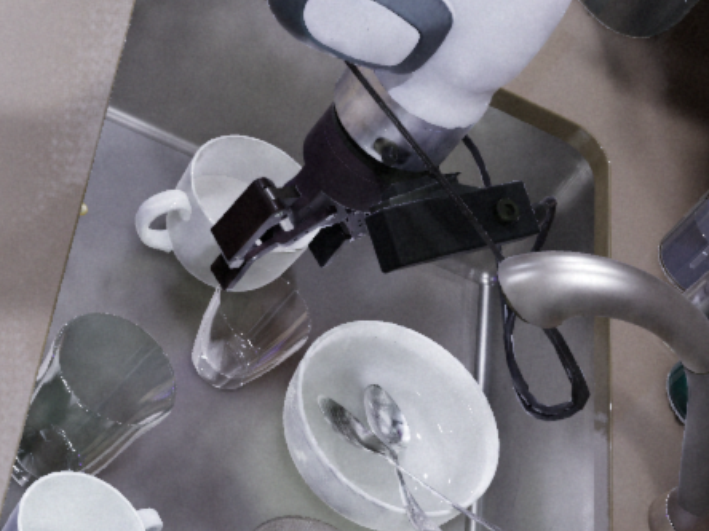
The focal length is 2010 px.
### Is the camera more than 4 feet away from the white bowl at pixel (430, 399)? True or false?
true

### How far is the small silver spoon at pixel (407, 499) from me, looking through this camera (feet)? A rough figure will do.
Its depth is about 5 feet.

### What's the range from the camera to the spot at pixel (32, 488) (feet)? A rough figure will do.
It's roughly 4 feet from the lens.

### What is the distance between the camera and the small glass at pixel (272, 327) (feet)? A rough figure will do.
5 feet, roughly.

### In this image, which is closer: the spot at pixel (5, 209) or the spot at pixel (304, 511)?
The spot at pixel (5, 209) is nearer.

